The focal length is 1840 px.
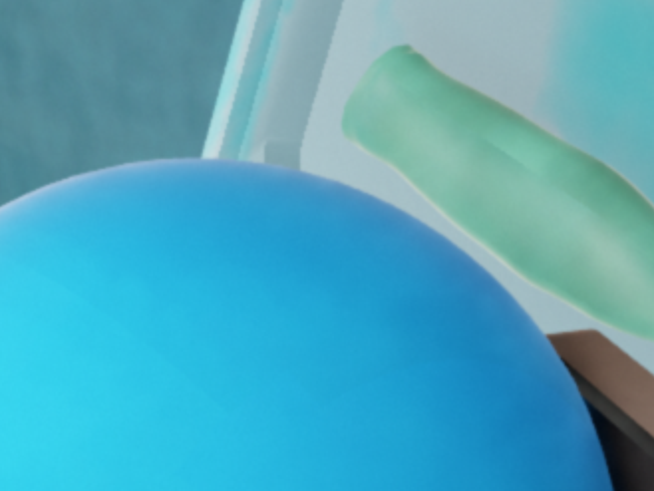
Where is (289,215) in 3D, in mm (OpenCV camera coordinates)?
(-3, -2, 123)

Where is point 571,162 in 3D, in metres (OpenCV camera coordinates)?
(0.038, -0.013, 0.292)

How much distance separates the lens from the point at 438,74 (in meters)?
0.31

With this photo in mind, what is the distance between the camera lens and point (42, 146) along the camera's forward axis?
419 mm

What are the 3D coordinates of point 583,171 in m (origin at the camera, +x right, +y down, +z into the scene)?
(0.040, -0.012, 0.291)

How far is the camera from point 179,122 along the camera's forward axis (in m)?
0.38

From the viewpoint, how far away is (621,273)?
0.28 meters

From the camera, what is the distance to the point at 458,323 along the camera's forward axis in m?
0.12

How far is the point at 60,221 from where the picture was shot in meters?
0.12

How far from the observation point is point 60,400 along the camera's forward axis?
0.11 m

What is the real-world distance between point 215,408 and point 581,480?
2.8 cm

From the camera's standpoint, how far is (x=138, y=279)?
116 mm

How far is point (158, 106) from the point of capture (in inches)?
15.18
